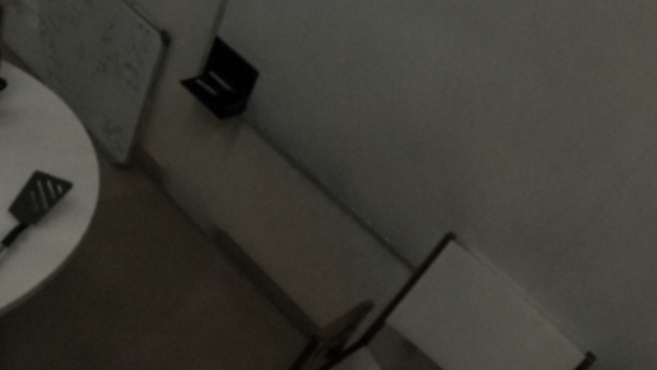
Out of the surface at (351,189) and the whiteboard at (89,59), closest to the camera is the surface at (351,189).
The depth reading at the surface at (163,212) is 2.58 m.
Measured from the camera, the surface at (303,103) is 2.05 m away.
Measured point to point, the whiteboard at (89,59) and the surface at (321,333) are 1.57 m apart.
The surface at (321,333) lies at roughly 1.63 m from the camera.
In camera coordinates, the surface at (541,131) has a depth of 1.63 m.
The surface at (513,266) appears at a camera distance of 1.80 m.
